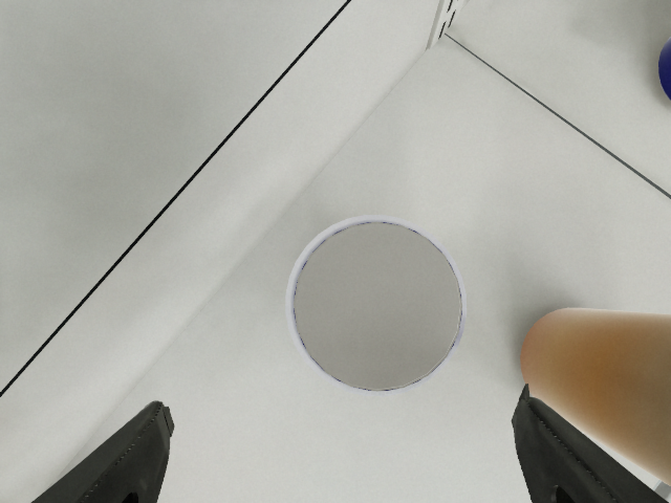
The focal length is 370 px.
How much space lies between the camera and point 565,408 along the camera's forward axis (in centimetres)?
17.8

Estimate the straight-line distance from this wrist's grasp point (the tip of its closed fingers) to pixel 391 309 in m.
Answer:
0.035

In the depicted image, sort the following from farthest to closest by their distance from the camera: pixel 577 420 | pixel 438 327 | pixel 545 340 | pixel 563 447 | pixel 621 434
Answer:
1. pixel 545 340
2. pixel 577 420
3. pixel 621 434
4. pixel 438 327
5. pixel 563 447

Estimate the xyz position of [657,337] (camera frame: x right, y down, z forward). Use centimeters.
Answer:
(11.6, 3.1, 13.4)

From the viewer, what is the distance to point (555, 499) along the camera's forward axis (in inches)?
3.31

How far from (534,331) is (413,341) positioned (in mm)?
134

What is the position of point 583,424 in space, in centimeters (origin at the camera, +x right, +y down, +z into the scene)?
(11.2, 7.8, 16.9)

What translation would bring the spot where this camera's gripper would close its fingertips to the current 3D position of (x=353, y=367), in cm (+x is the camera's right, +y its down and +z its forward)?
(0.4, -0.7, 1.8)

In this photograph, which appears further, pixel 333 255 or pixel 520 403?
pixel 333 255

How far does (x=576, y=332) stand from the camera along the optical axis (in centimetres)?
17.9

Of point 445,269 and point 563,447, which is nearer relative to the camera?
point 563,447

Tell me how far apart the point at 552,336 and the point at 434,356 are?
11.4 cm

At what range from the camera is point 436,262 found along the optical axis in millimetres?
120

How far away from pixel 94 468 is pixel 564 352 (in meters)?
0.189

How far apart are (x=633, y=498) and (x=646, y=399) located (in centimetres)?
8.0

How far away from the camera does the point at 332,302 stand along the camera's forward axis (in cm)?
12.1

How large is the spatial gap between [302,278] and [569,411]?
147 mm

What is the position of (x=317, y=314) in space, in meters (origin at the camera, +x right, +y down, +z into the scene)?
(-0.006, 0.020, 0.121)

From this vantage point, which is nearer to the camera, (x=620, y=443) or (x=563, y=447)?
(x=563, y=447)

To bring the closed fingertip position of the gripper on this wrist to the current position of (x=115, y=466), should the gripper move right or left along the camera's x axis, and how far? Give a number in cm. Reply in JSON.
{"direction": "left", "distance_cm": 4.6}

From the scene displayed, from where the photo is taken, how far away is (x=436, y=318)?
0.388 feet

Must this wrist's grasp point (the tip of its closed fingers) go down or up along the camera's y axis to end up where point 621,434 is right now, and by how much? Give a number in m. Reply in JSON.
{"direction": "down", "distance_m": 0.025}

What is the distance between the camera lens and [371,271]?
0.121 m

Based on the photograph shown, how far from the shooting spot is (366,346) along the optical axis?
119 mm

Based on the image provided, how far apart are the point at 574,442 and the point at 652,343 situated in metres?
0.085

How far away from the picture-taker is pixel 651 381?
0.412 ft

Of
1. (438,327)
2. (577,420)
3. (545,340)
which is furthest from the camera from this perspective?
(545,340)
